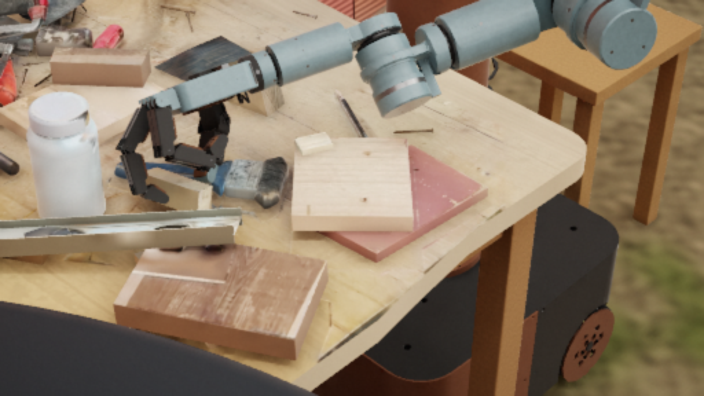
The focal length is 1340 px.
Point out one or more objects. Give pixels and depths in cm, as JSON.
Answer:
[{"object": "large pale board", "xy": [329, 180], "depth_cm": 151.5}, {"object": "dark brown plank", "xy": [223, 296], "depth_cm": 135.2}, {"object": "metal channel bar", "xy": [50, 239], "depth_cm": 140.3}, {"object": "brown wood bar", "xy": [77, 73], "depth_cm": 168.1}, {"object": "red board", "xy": [443, 202], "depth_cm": 152.0}, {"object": "white glue bottle", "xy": [57, 161], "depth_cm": 143.4}]

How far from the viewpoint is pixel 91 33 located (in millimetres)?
1780

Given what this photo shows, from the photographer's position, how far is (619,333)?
2.46 meters

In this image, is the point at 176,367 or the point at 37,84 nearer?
the point at 176,367

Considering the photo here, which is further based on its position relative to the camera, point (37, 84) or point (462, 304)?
point (462, 304)

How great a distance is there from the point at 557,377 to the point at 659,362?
0.25 meters

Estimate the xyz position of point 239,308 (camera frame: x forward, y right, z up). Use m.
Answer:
(1.338, -0.112, -0.110)

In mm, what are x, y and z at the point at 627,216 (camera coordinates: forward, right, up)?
(2730, 560, -38)

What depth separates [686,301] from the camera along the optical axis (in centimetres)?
252.7

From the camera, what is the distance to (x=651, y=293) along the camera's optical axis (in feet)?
8.35

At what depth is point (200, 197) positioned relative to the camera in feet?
4.86

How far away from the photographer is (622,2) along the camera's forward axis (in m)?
1.47

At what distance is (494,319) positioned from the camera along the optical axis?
69.15 inches

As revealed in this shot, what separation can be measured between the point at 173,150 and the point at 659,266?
1445 millimetres

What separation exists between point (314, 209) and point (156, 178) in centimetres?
18.5

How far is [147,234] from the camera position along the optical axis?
140.0 centimetres

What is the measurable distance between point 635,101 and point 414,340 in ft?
4.11

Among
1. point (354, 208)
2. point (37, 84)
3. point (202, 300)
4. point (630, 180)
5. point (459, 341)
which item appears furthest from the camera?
point (630, 180)
